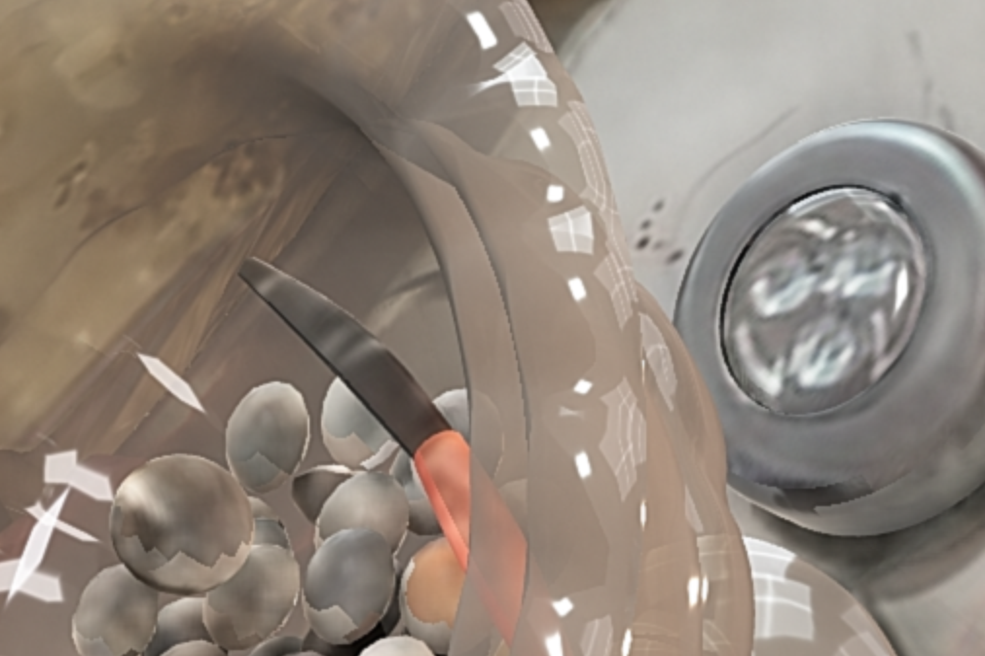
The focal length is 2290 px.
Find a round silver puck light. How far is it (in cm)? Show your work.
Location: (925, 343)
Edges: (815, 134), (944, 511)
Size in the image = √((944 − 815)² + (511 − 134)²) = 398 px
True size ≈ 7.0 cm
Depth = focal length × true size ÷ size in the image = 2290 × 7.0 ÷ 398 = 40.3 cm
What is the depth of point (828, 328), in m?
0.384
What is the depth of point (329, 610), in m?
0.321
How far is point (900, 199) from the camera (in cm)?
38.3
